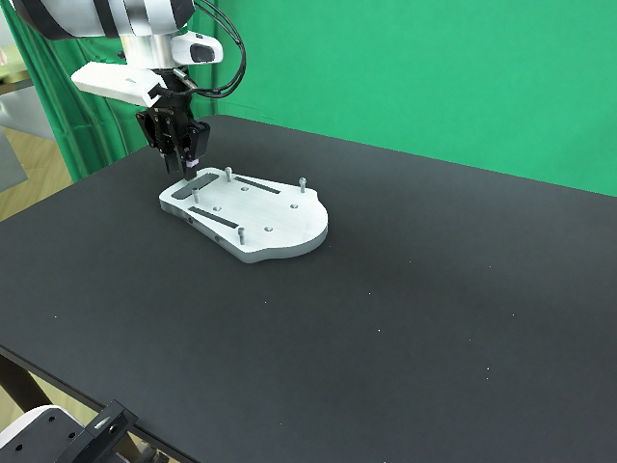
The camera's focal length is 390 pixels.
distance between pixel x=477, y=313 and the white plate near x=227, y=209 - 15 in.
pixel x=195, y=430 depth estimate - 14 in.
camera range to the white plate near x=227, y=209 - 24 in.
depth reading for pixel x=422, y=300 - 19 in.
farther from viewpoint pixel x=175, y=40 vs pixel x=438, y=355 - Pixel x=175, y=40.
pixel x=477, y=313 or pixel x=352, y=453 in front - Pixel x=352, y=453.
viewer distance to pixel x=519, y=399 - 15 in.
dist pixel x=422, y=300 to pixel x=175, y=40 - 18 in.
